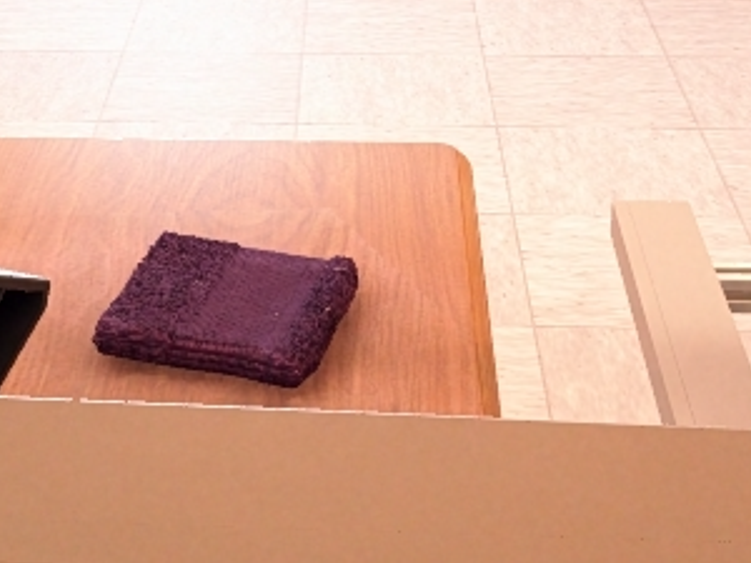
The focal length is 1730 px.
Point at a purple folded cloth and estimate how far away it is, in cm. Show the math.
Pixel: (194, 276)
Endpoints: (125, 287), (334, 325)
Size in the image = sqrt((334 - 125)^2 + (325 - 287)^2) = 212 px
True size ≈ 10.2 cm
Depth = focal length * true size / size in the image = 1730 * 10.2 / 212 = 83.2 cm
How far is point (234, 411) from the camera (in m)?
0.344
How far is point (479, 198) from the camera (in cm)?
239.4
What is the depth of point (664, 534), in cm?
30.5
